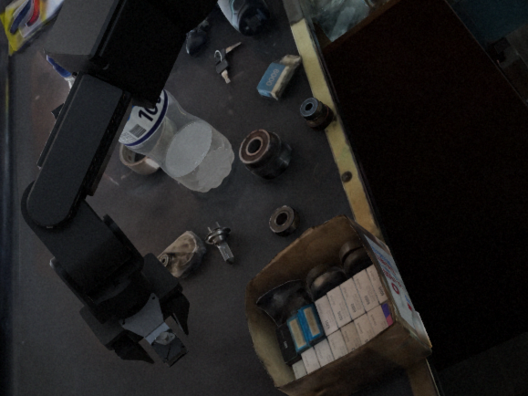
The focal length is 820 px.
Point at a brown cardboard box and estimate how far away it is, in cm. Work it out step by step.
Location: (332, 383)
Endpoints: (253, 347), (401, 277)
Size in pixels = √((401 - 253)² + (347 - 277)²) = 164 px
Actual size ≈ 15.6 cm
Depth = focal length × actual size / size in pixels = 820 × 15.6 / 164 = 78.0 cm
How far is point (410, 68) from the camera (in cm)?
117.0
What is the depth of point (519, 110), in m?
1.261
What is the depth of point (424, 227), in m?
1.472
